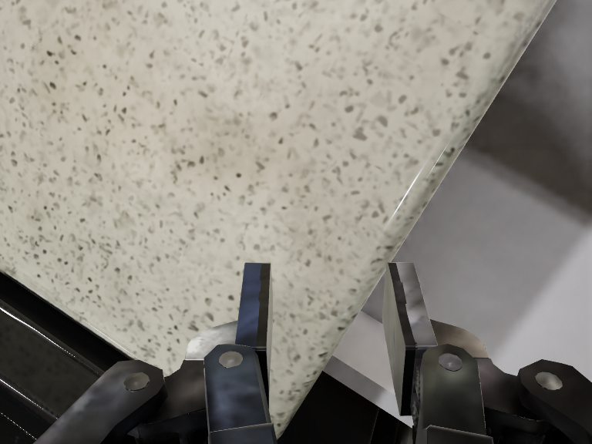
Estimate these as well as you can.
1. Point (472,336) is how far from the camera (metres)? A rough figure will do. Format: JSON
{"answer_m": 0.14}
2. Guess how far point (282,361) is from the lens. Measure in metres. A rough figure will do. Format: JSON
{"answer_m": 0.28}
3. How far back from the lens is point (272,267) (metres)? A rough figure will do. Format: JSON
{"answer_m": 0.27}
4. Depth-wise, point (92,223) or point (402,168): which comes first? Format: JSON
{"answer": "point (402,168)"}
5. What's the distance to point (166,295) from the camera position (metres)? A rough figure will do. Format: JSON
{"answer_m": 0.29}
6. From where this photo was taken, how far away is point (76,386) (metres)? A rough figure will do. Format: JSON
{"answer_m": 0.28}
